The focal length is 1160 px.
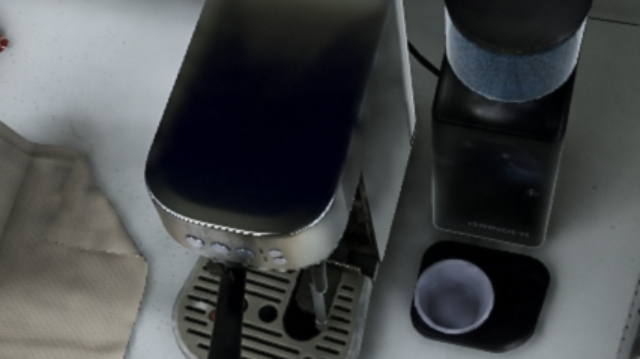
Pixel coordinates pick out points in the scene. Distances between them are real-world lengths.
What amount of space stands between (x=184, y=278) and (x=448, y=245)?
277mm

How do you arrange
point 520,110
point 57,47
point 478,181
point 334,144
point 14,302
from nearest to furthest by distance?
point 334,144, point 520,110, point 478,181, point 14,302, point 57,47

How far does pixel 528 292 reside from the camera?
1.165 m

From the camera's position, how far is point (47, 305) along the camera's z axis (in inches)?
47.88

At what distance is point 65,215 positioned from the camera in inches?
49.58

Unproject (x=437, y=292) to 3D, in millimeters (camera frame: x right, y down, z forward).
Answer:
(118, 113, 1170)

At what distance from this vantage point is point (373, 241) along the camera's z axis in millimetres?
1149

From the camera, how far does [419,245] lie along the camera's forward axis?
1214 mm

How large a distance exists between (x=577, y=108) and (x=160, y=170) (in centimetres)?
53.4

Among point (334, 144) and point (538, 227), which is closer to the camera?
point (334, 144)

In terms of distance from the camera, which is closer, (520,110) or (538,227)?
(520,110)

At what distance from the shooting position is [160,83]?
4.374 feet

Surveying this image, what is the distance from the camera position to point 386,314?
1.183 metres

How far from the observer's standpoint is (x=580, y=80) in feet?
4.218

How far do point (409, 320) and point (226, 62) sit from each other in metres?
0.357

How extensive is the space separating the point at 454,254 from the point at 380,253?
8.1 centimetres

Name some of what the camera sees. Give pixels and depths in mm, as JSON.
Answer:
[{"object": "silver espresso machine", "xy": [322, 38], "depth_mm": 978}, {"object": "plastic cup", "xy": [448, 304], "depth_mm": 1164}, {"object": "black coffee grinder", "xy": [483, 174], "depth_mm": 1082}, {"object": "black portafilter handle", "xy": [221, 349], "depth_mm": 963}]

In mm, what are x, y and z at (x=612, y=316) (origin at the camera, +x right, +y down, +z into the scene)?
(291, 136, 1161)
